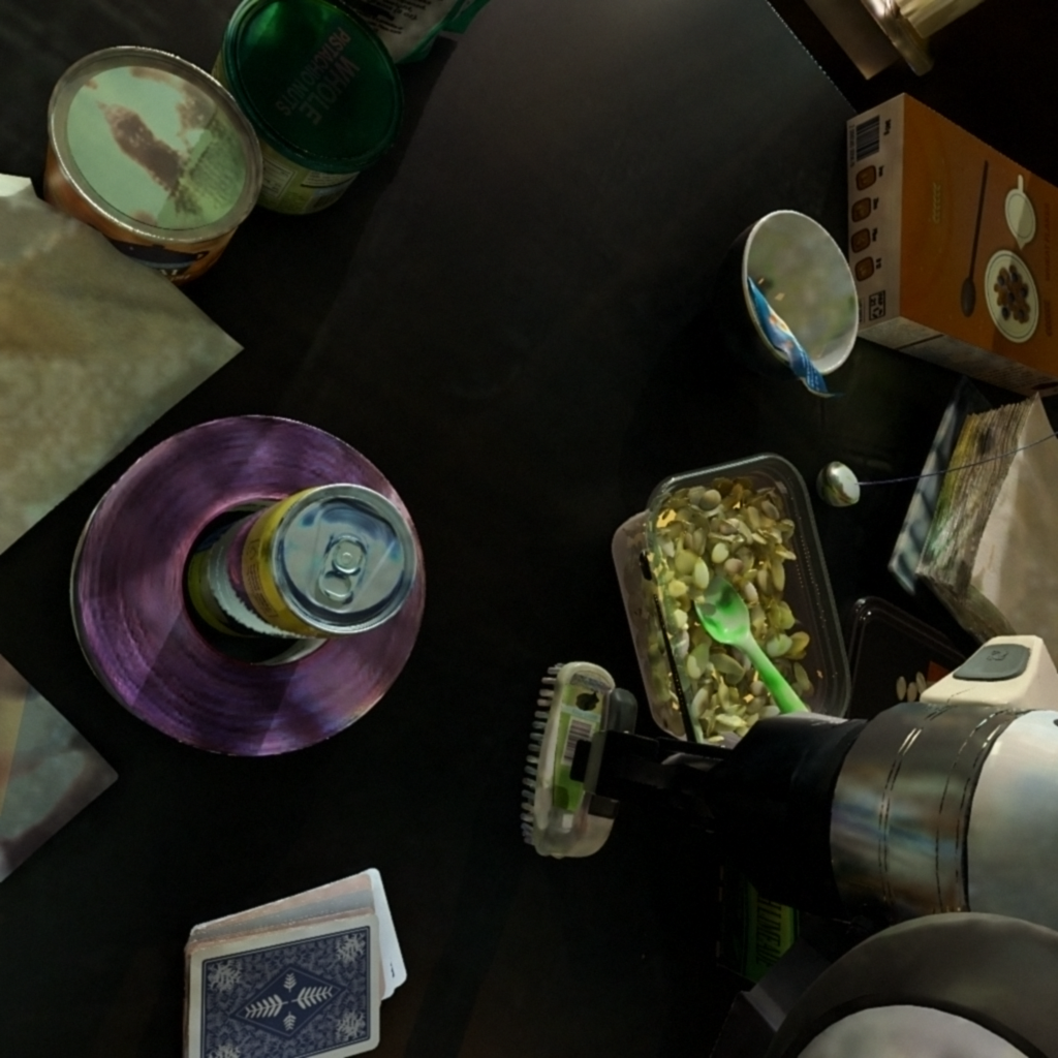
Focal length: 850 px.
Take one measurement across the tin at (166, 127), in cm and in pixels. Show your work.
Physical span ≈ 8.8 cm
Endpoints: (97, 230), (204, 72)
Span in pixels = sqrt((204 - 97)^2 + (230 - 72)^2) = 191 px
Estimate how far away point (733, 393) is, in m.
0.63
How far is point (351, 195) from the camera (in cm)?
47.9
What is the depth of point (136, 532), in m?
0.36
